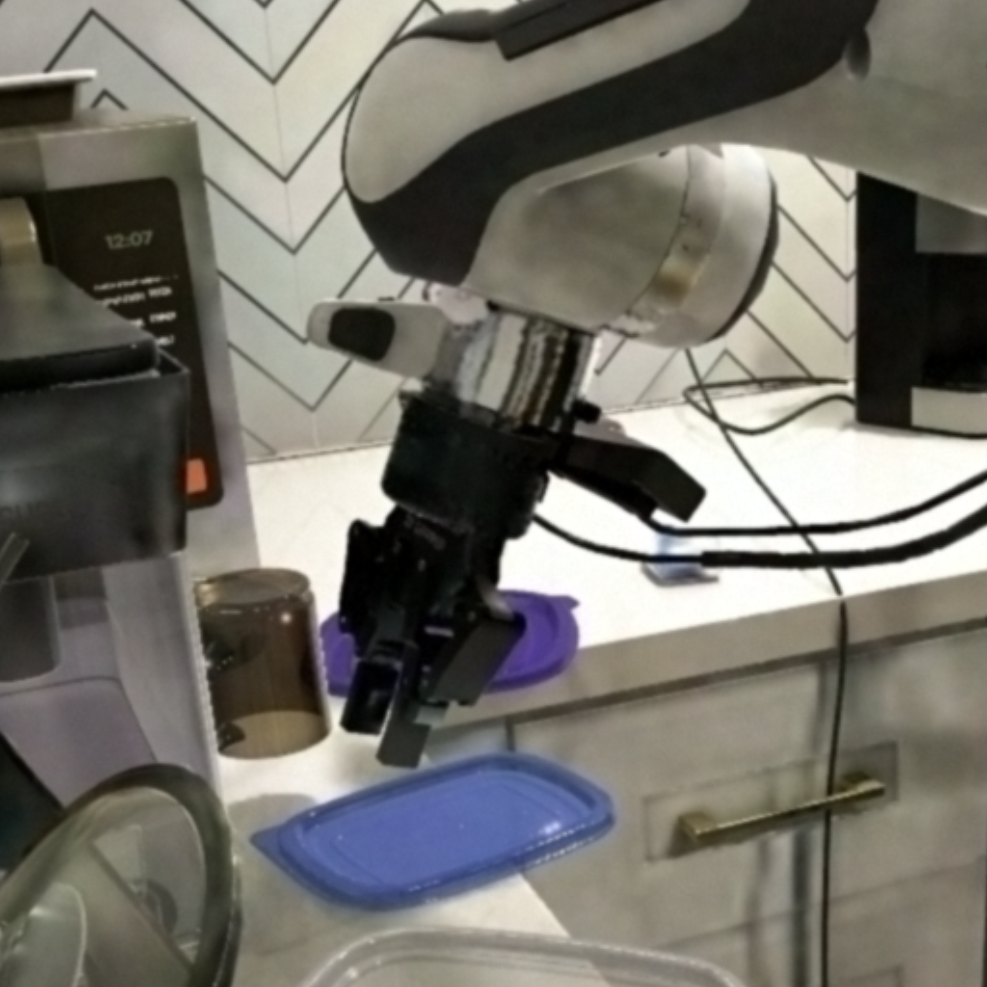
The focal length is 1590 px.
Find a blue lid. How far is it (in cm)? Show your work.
Pixel: (479, 799)
Edge pixels: (293, 880), (591, 781)
Span in the image = sqrt((591 - 293)**2 + (880 - 781)**2) = 314 px
Real span ~ 16.0 cm
Distance = focal length * real span / span in the image = 1590 * 16.0 / 314 = 81.0 cm
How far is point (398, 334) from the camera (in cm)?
72.1
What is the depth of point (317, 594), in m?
1.145
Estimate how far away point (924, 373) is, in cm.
149.1
